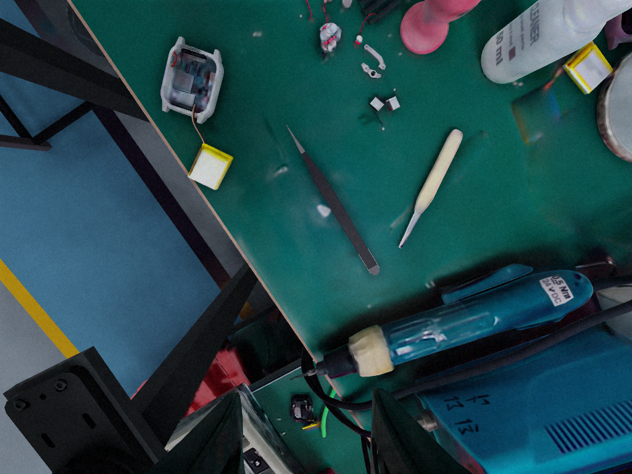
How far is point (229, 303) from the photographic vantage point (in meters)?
0.60

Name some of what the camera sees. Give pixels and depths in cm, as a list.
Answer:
- black pointed tweezers (356, 238): 24.5 cm
- blue electric screwdriver (531, 307): 22.4 cm
- white bottle (578, 20): 15.3 cm
- pink stand (427, 32): 20.5 cm
- wired battery (203, 171): 23.4 cm
- white watch case (180, 94): 22.1 cm

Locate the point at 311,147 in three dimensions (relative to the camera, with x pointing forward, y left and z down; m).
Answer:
(0.237, 0.004, -0.068)

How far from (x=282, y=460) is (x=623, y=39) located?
0.66m

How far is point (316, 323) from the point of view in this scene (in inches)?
10.36

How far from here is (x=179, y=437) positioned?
492mm

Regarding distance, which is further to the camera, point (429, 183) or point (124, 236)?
point (124, 236)

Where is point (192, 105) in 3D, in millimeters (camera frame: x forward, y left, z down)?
(223, 88, -94)

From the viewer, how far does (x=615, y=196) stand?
0.24 meters

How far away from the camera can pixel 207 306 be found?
104.9cm

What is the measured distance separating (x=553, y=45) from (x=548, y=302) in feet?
0.54

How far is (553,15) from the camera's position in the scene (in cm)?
15.9

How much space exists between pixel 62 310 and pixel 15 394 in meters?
1.00

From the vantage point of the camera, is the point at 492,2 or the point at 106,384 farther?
the point at 106,384

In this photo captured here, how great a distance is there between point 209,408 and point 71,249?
0.83 meters

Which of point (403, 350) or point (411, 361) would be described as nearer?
point (403, 350)

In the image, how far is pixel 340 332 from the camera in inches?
10.42

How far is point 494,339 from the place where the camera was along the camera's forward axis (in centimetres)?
26.7
